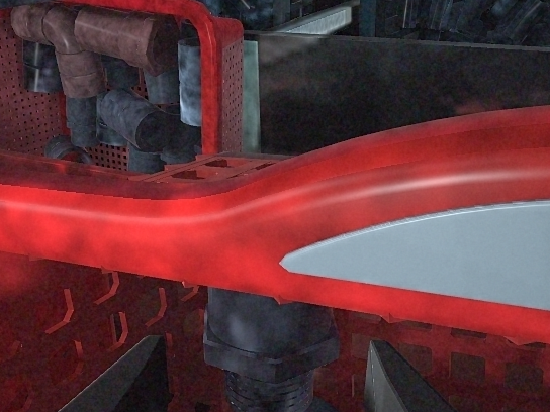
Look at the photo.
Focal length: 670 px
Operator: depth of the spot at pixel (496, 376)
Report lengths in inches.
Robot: 6 in
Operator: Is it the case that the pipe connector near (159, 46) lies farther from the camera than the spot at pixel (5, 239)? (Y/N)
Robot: Y
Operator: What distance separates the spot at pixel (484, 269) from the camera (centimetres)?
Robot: 6 cm
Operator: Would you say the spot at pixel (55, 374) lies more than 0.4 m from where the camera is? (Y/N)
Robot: N
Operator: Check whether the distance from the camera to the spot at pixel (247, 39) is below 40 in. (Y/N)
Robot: Y
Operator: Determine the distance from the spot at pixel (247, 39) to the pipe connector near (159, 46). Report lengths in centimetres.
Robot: 8 cm
